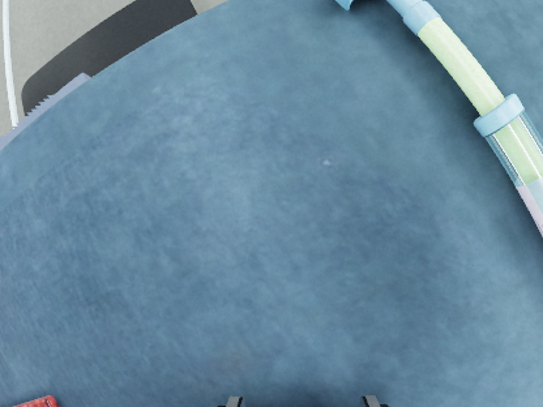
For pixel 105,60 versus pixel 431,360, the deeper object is pixel 105,60.
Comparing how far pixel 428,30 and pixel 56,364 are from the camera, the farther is pixel 56,364.
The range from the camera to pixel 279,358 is 17.3 cm.
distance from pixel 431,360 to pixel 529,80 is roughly 18.6 cm
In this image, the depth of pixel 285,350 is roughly 17.3 cm.
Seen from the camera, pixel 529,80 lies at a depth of 16.8 cm.
